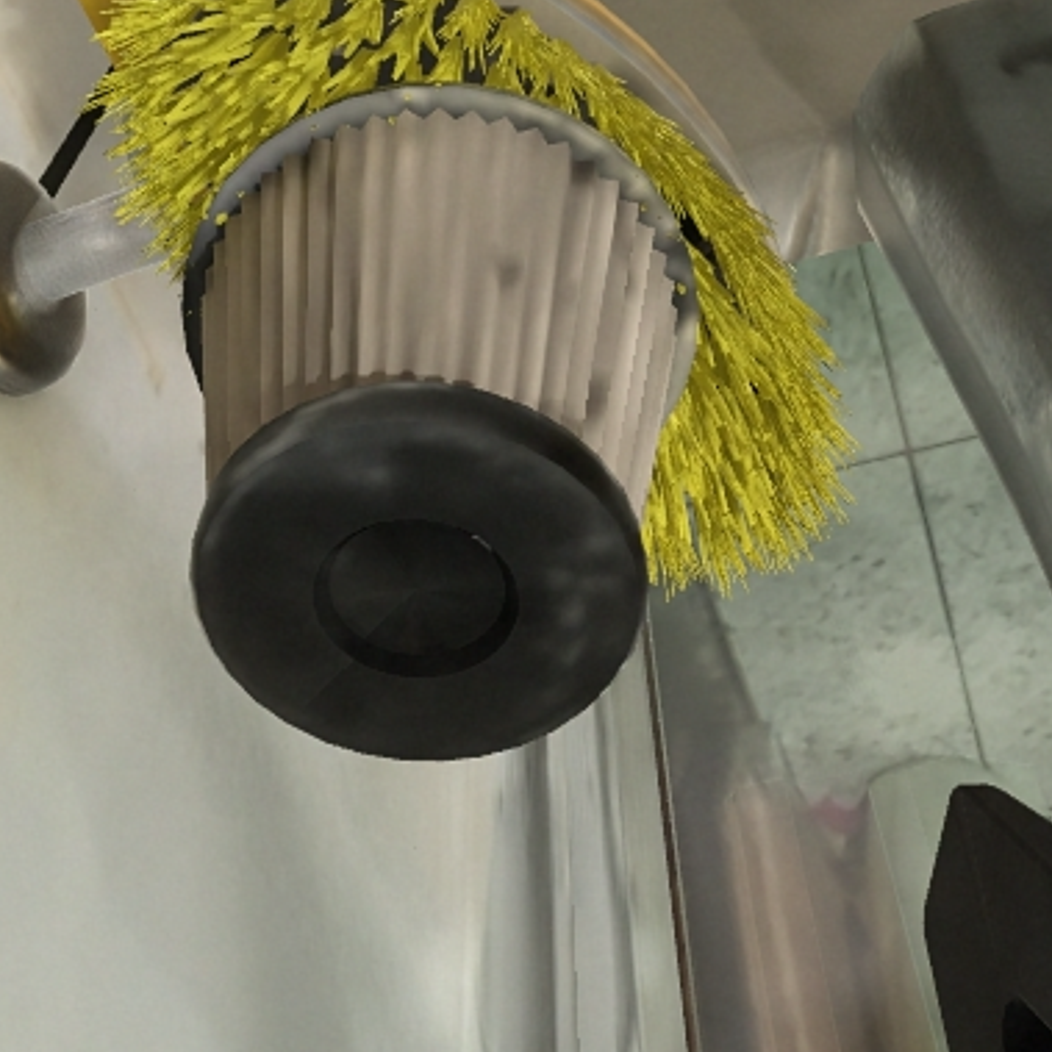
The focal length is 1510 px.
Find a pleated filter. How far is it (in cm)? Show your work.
Location: (481, 242)
Edge pixels: (439, 81), (439, 759)
Apparent span = 759 − 81 = 678 px
Real span ≈ 8.3 cm
Depth = focal length × real span ÷ apparent span = 1510 × 8.3 ÷ 678 = 18.5 cm
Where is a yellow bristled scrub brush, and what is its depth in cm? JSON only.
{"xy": [359, 15], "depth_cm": 19.7}
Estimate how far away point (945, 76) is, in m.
0.361
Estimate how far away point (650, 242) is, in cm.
19.4
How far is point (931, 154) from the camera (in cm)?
35.5
